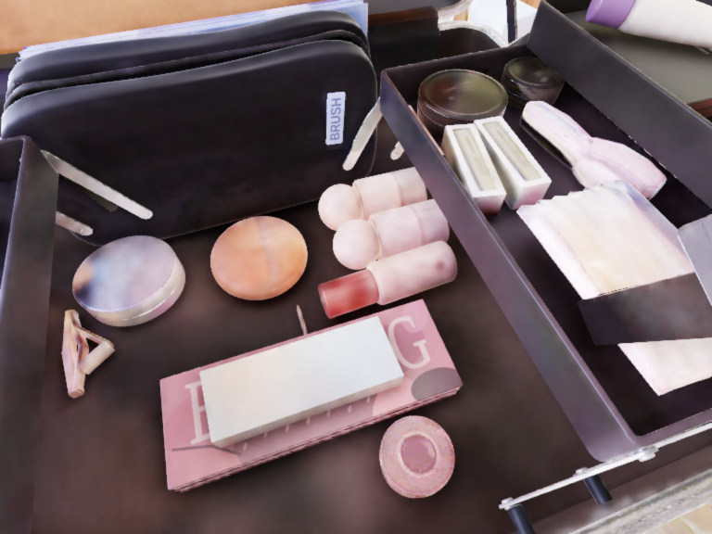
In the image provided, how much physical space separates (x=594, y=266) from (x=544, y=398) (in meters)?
0.128

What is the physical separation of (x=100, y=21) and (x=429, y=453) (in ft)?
1.299

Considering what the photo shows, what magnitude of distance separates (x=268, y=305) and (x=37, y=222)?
0.154 m

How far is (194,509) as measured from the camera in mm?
239

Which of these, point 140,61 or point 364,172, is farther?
point 364,172

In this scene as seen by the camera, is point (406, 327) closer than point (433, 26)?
Yes

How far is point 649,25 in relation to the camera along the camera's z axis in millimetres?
256

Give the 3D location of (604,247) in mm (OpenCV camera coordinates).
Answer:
(118, -9, 192)

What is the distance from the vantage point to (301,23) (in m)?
0.293

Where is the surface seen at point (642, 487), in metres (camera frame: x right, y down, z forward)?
(0.140, 0.107, 0.197)

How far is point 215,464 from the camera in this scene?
0.760ft

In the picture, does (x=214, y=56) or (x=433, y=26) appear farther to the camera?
(x=433, y=26)

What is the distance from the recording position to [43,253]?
21.4 centimetres

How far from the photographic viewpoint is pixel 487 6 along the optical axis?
1.091 meters

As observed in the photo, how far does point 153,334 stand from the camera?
0.305 meters

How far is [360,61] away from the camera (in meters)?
0.292

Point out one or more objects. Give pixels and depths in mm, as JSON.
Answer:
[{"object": "rectangular box", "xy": [254, 410], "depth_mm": 230}, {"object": "orange disc", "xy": [274, 249], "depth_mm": 325}, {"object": "pink round jar", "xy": [404, 454], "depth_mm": 230}, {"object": "round compact", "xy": [114, 276], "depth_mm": 301}]

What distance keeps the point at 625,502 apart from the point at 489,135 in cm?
20.2
